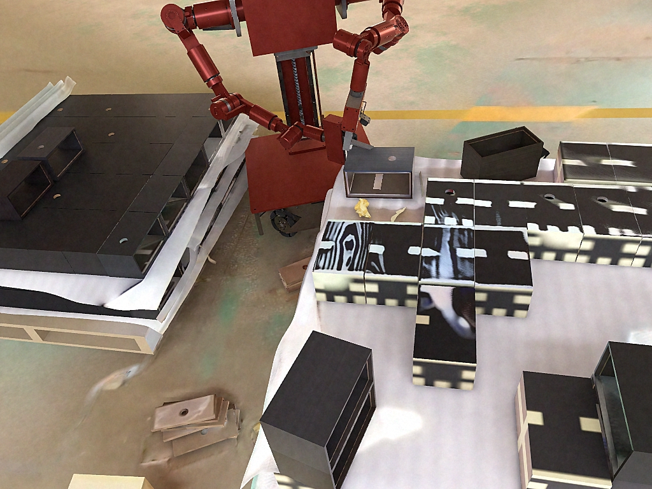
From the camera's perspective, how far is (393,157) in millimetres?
1693

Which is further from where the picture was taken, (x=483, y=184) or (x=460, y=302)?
(x=483, y=184)

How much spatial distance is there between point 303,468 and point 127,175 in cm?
143.9

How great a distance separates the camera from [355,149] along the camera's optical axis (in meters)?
1.741

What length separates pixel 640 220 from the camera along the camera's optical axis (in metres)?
1.382

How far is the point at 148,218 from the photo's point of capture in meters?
1.827

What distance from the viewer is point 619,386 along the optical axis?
3.022ft

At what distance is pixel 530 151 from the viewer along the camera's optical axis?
1.637 m

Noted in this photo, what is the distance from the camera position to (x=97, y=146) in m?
2.231

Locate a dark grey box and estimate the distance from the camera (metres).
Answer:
(364, 160), 1.692 metres

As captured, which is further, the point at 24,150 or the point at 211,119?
the point at 211,119

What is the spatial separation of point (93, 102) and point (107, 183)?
2.493 feet

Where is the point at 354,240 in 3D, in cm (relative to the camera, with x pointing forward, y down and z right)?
(141.8, -0.9, 7.6)

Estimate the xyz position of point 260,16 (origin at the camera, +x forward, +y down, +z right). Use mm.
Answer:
(1744, -755, -217)

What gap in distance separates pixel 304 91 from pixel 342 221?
0.978 metres

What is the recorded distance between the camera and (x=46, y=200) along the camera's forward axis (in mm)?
1970

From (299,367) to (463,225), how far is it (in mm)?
659

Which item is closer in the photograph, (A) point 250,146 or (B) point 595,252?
(B) point 595,252
